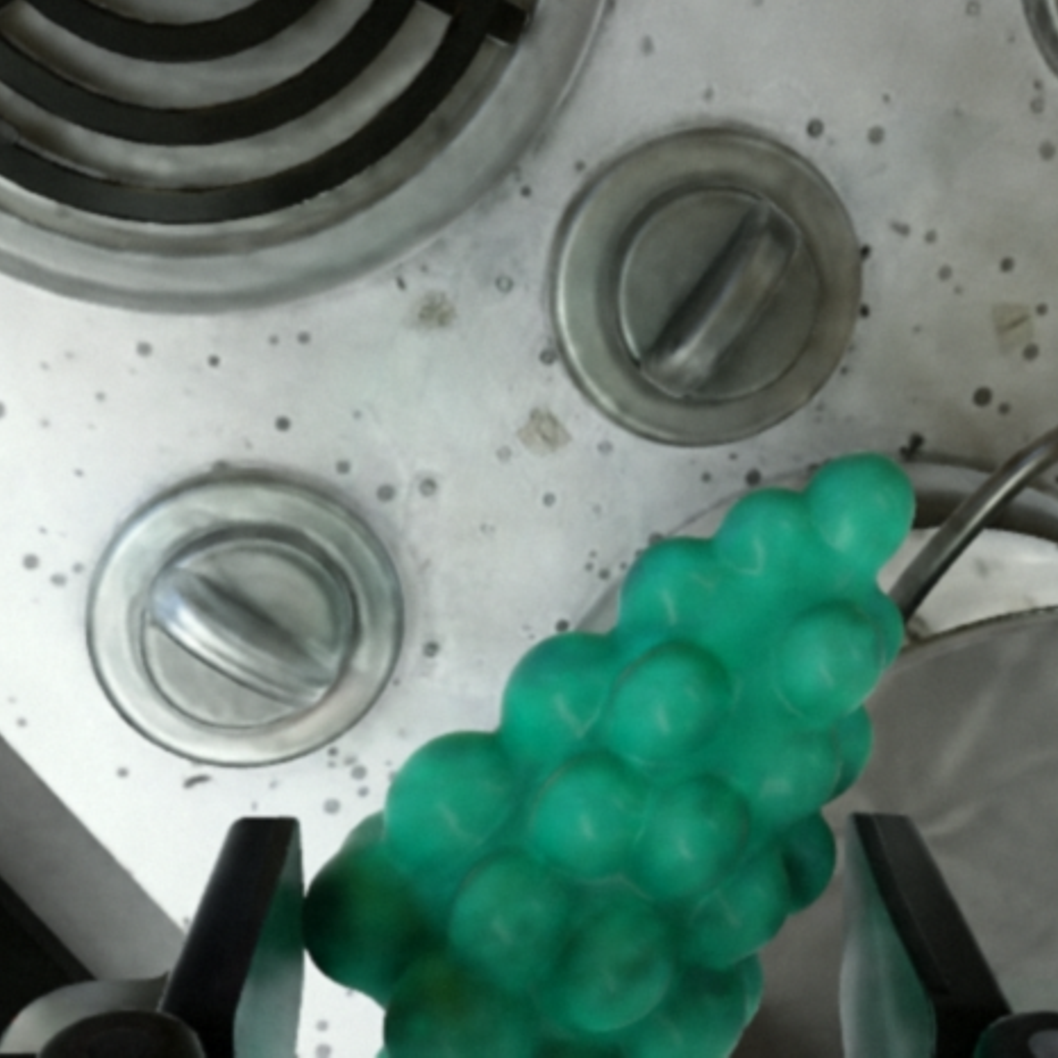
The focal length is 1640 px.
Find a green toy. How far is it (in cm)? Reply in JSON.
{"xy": [607, 888], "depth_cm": 14.9}
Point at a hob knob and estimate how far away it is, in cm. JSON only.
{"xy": [684, 275], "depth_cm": 26.4}
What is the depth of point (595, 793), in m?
0.146
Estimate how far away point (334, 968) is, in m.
0.158
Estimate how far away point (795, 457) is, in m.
0.288
